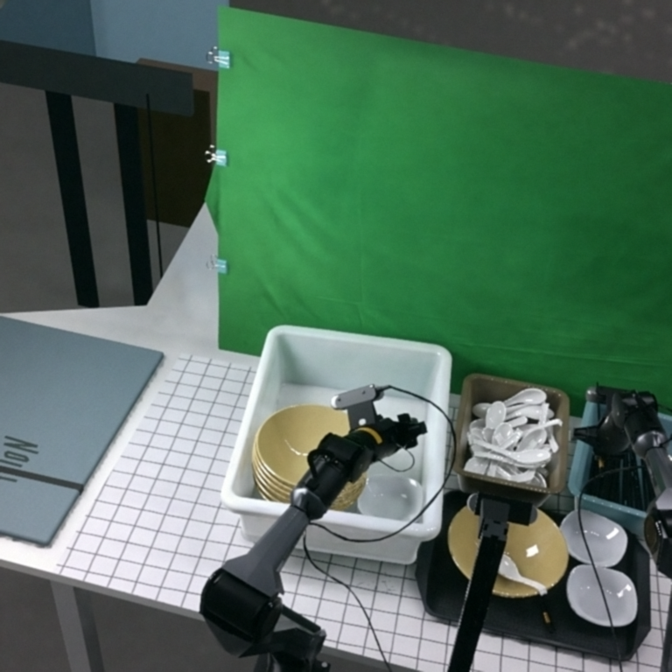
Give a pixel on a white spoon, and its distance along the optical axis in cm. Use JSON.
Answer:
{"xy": [530, 456], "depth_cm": 190.5}

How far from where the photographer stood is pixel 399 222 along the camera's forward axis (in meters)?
1.87

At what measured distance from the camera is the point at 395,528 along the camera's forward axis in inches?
64.99

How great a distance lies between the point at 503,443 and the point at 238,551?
57.3cm

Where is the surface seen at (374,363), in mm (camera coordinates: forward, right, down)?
(2051, 83, 60)

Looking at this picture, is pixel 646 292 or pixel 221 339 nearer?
pixel 646 292

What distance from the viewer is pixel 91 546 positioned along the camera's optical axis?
1762mm

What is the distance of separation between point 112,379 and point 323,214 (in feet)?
1.98

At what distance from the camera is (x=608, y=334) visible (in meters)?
1.94

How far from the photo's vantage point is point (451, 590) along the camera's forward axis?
68.12 inches

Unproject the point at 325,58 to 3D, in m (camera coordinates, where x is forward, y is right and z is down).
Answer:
(1.688, -0.018, -0.496)

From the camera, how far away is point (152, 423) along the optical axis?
201.0cm

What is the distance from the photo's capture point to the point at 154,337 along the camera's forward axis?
7.283 ft

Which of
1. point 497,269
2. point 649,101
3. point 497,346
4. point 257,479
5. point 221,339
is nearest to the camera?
point 649,101

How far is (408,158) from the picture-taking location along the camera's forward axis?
178.0 centimetres

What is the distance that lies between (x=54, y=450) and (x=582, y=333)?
43.45 inches

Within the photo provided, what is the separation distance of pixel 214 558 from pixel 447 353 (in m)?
0.65
